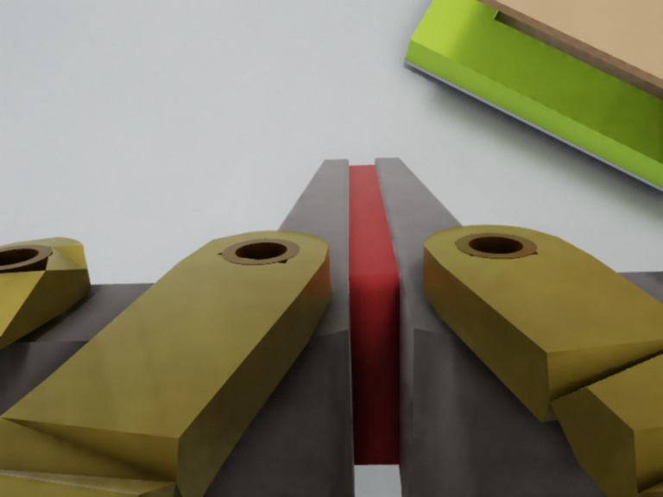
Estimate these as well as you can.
### Camera-to-point x=219, y=7 range?
Roughly 194 millimetres

### Depth of point x=400, y=177 from the viewer?
Roughly 90 millimetres

### Point x=13, y=96 closer than 140 millimetres to the lens? Write 1 for yes and 0 for no.
0

### Can you measure point x=400, y=177 to point x=13, y=96?
Roughly 152 millimetres

### Guess how far point x=435, y=173 is from the lens.
Roughly 182 millimetres

